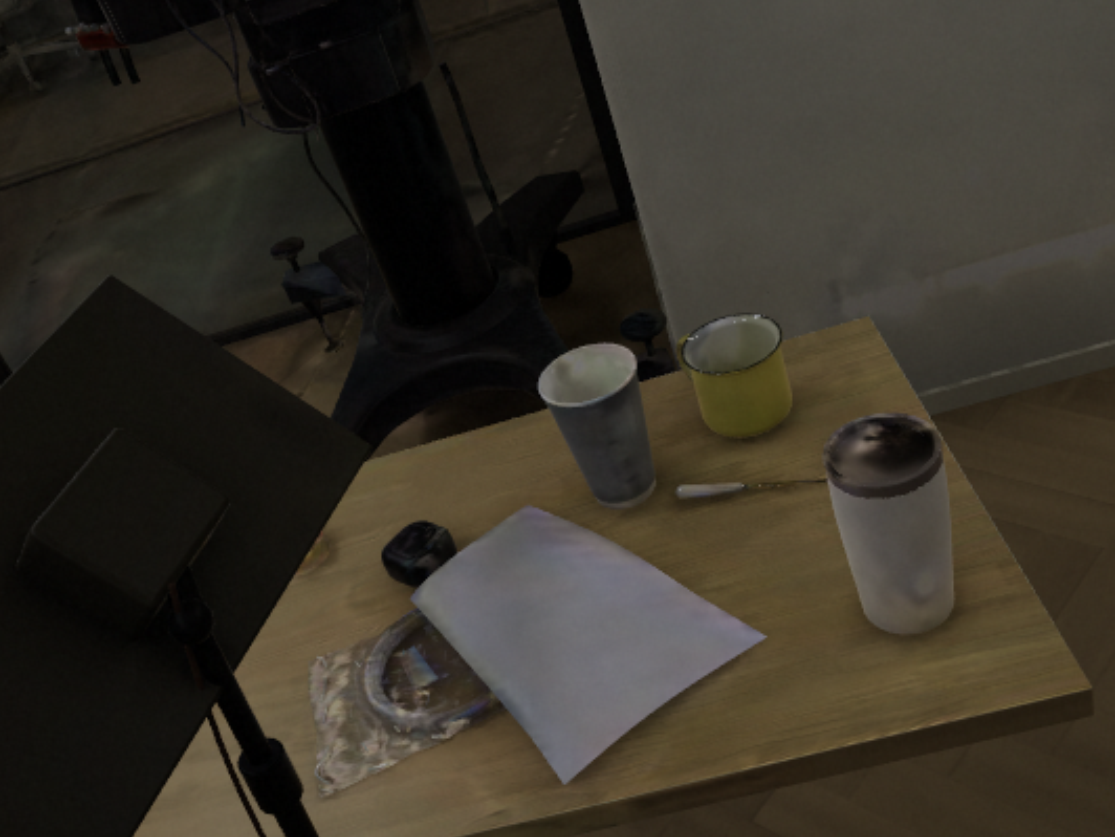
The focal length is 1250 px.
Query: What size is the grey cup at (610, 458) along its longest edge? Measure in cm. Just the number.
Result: 15.5
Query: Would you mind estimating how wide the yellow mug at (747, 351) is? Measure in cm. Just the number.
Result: 8.5
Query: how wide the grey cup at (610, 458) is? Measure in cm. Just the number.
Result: 7.6
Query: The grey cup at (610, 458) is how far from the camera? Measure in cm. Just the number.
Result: 111.6
